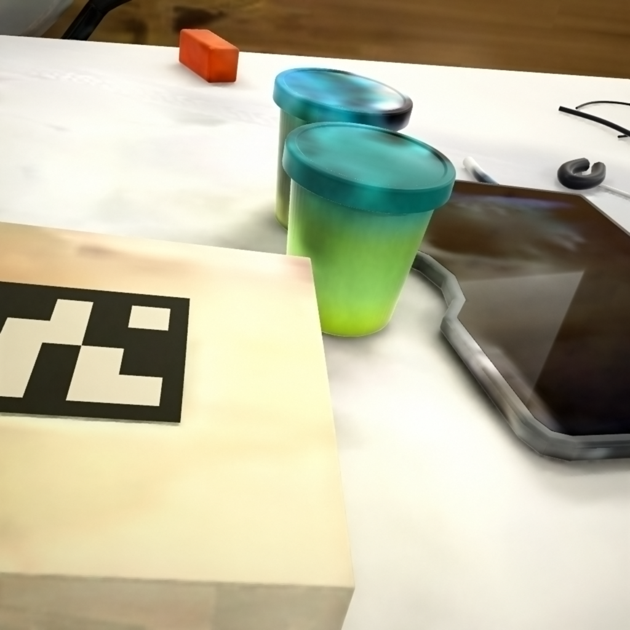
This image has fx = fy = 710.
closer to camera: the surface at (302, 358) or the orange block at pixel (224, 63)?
The surface at (302, 358)
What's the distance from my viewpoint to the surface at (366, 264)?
292 mm
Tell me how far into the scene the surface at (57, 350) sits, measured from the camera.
182 mm
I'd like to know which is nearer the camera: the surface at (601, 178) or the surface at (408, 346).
The surface at (408, 346)
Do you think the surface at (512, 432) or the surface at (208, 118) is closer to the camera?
The surface at (512, 432)
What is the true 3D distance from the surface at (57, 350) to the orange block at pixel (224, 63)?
460 mm
